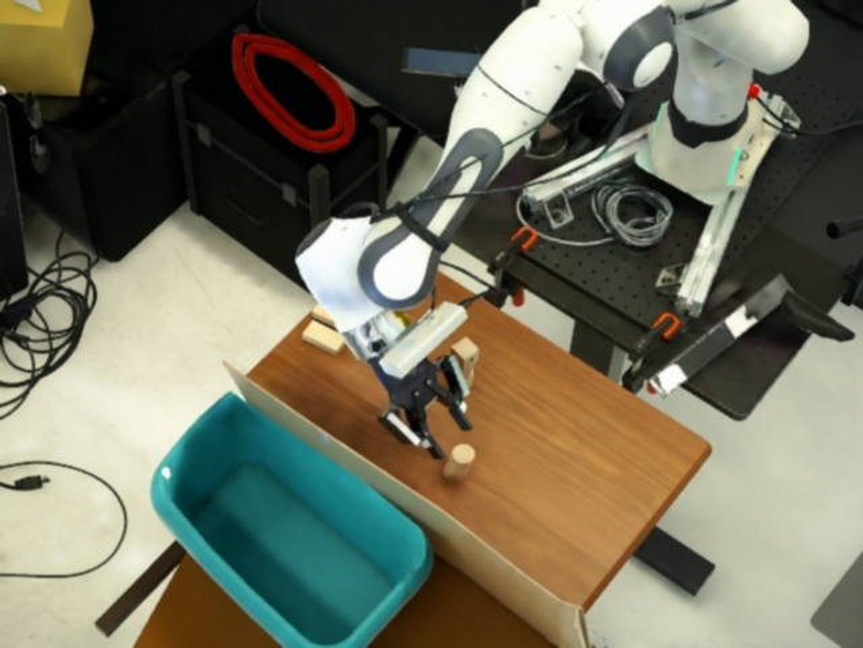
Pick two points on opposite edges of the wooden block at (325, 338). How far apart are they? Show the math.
True size: about 6.3 cm
Edge pixels: (306, 328), (343, 347)
Size in pixels = sqrt((343 - 306)^2 + (347 - 328)^2) = 42 px
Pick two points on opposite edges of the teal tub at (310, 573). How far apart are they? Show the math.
True size: about 23.8 cm
Edge pixels: (228, 594), (340, 466)
Size in pixels = sqrt((340 - 228)^2 + (594 - 466)^2) = 170 px
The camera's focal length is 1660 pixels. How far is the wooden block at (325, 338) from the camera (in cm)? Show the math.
Depth = focal length * true size / size in pixels = 1660 * 6.3 / 42 = 249.0 cm
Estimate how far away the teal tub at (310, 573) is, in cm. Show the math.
Depth = focal length * true size / size in pixels = 1660 * 23.8 / 170 = 232.4 cm
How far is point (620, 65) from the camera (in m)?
2.086
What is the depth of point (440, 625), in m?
2.357
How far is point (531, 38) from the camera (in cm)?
205.5
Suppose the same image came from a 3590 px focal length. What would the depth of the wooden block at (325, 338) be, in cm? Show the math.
Depth = focal length * true size / size in pixels = 3590 * 6.3 / 42 = 538.5 cm
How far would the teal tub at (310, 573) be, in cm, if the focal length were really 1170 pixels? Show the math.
Depth = focal length * true size / size in pixels = 1170 * 23.8 / 170 = 163.8 cm
